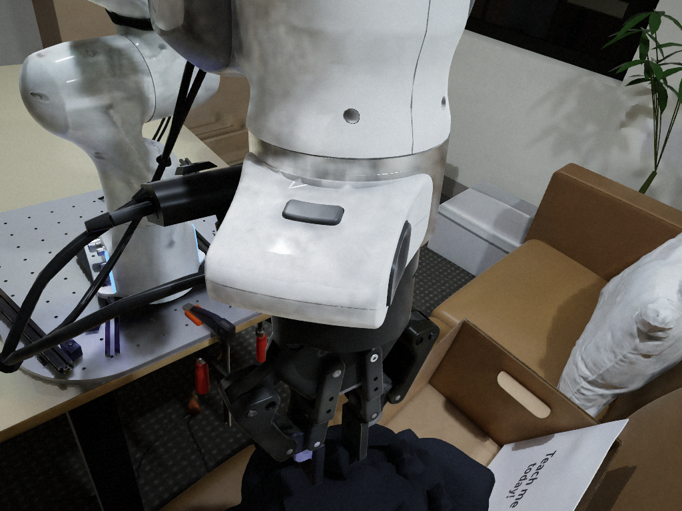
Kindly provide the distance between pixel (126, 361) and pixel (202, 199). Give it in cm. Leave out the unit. 58.6
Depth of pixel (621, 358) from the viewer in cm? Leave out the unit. 103.5
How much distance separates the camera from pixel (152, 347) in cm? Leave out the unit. 78.8
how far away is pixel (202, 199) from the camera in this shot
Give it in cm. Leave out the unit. 26.5
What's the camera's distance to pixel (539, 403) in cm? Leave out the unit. 88.8
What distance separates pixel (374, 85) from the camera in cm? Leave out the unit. 17.7
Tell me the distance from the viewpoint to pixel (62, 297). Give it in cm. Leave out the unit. 83.8
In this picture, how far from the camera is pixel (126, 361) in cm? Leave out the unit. 76.2
